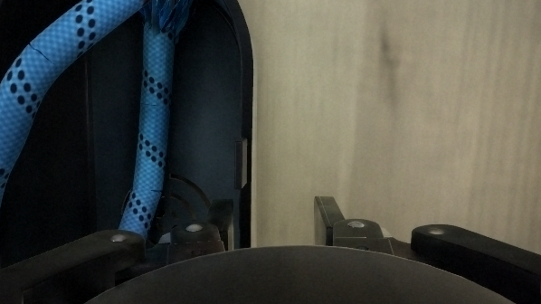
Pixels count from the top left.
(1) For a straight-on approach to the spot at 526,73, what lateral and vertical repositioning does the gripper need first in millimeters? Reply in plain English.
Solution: Just 104 millimeters right and 52 millimeters up.
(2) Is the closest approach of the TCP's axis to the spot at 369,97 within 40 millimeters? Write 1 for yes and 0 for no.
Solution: 0
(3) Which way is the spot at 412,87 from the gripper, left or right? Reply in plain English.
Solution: Confirmed: right.
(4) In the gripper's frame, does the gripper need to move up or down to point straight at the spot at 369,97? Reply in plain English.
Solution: Move the gripper up.
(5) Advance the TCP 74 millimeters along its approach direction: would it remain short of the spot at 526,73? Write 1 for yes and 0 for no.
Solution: 0
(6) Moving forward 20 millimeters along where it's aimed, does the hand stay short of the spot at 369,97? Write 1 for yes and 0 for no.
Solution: 1
